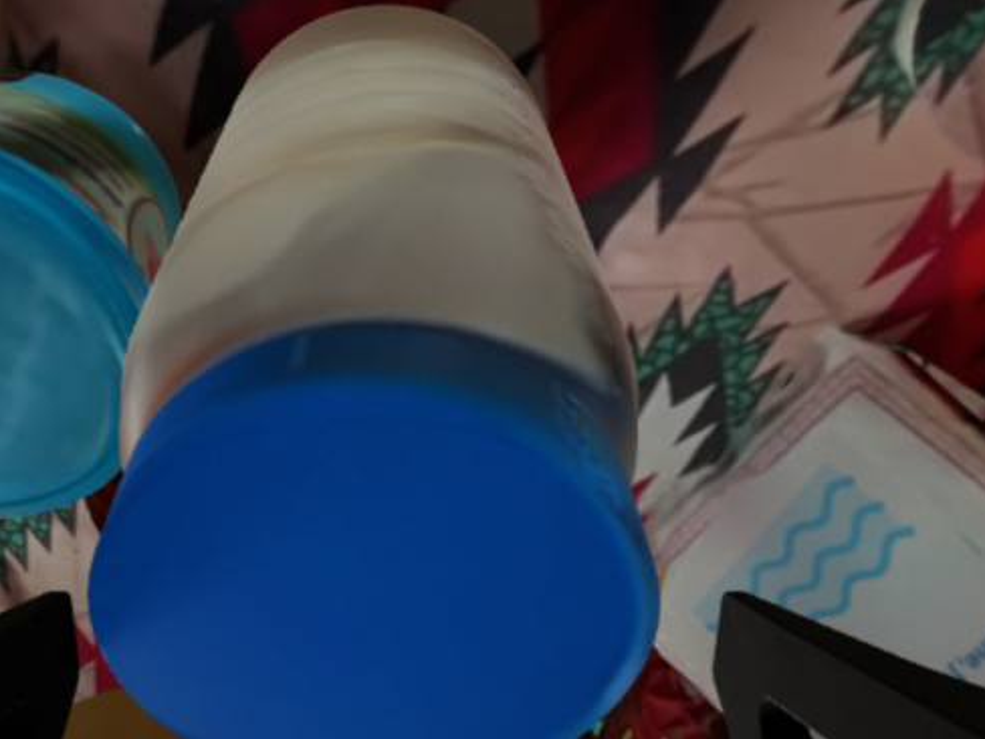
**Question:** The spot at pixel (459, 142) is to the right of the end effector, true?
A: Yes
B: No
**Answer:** A

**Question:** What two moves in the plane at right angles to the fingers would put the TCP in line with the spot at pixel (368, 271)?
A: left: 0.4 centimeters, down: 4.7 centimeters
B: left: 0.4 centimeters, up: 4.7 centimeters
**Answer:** B

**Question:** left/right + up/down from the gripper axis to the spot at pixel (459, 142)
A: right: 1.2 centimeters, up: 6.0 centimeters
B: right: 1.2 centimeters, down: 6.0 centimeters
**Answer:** A

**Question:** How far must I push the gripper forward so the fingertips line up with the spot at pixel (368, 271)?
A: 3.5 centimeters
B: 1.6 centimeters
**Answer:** B

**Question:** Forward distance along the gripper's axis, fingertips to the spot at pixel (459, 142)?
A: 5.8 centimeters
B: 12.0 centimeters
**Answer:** A

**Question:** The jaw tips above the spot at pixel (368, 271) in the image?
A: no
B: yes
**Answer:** A

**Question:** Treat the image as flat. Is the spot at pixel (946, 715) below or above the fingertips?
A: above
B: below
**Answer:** B

